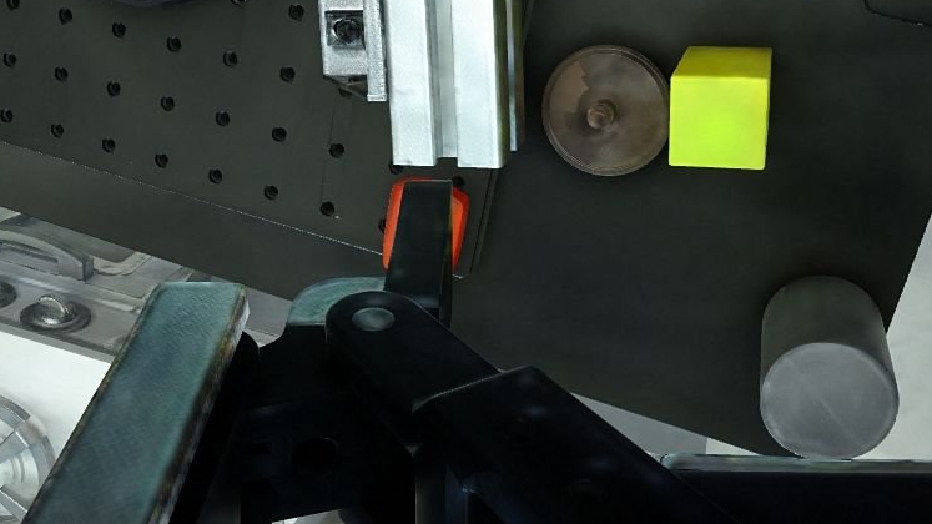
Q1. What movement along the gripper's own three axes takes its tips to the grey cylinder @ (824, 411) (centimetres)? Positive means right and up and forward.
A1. (8.0, -14.3, 14.0)

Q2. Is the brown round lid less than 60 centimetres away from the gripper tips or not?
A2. yes

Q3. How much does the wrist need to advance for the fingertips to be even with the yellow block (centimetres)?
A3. 16.4

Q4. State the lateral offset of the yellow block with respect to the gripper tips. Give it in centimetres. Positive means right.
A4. 4.5

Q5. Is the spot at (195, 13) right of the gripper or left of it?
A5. left

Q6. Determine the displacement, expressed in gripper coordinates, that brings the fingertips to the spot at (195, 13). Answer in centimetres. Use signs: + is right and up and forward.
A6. (-14.9, -4.6, 26.4)

